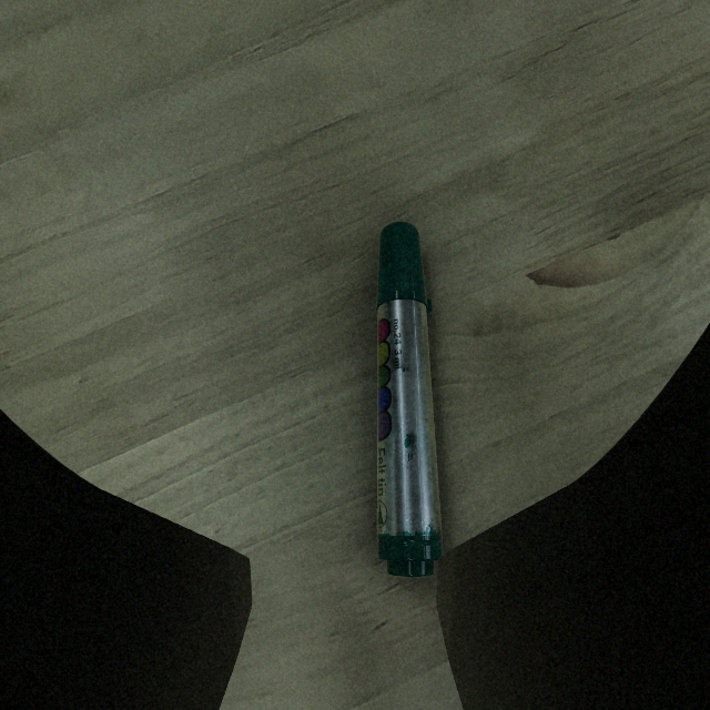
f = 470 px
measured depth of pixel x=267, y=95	21.5 cm
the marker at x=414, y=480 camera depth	13.9 cm
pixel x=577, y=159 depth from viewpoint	19.2 cm
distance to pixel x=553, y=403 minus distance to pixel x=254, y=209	-3.4 cm
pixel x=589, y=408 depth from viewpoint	16.1 cm
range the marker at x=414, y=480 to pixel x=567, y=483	5.4 cm
